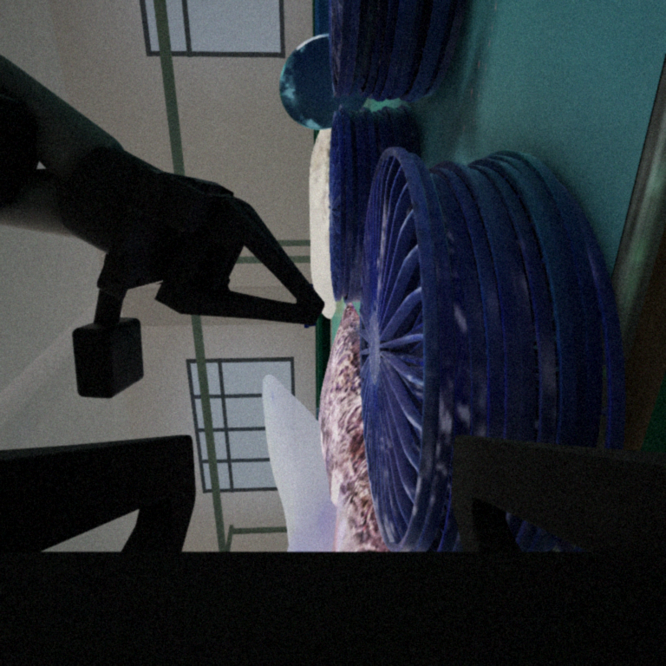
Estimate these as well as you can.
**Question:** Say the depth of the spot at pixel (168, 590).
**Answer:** 2.1 centimetres.

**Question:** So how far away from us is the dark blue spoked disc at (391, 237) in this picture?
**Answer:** 15.8 centimetres.

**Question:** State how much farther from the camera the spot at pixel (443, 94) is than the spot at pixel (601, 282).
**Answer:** 14.8 centimetres.

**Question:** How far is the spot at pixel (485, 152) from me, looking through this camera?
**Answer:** 21.0 centimetres.

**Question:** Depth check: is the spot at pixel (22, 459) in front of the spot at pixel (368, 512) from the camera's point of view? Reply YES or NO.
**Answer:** YES.

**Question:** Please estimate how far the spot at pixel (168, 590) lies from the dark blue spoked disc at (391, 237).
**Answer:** 14.5 centimetres.

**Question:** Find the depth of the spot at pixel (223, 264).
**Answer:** 27.7 centimetres.

